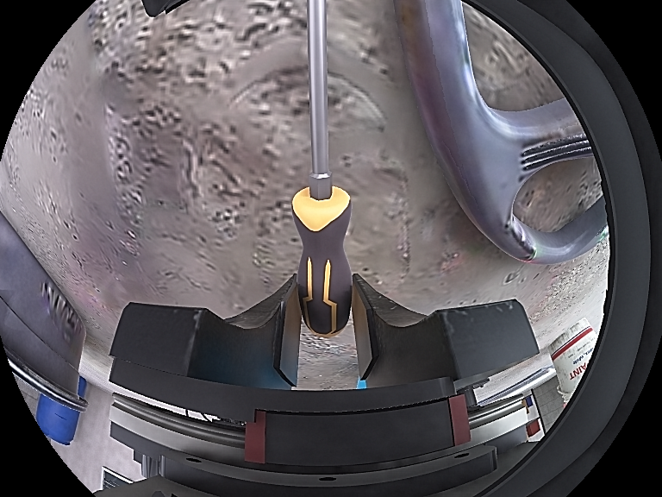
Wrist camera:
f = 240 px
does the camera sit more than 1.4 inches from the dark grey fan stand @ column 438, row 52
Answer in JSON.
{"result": true}

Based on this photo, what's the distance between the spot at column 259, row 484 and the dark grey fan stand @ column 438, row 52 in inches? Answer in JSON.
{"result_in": 5.6}

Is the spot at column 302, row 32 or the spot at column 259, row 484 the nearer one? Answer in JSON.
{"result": "spot at column 259, row 484"}

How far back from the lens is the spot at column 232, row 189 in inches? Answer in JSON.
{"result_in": 5.7}

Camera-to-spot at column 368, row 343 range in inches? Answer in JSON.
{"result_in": 3.3}

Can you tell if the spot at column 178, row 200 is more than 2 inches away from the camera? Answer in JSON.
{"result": true}

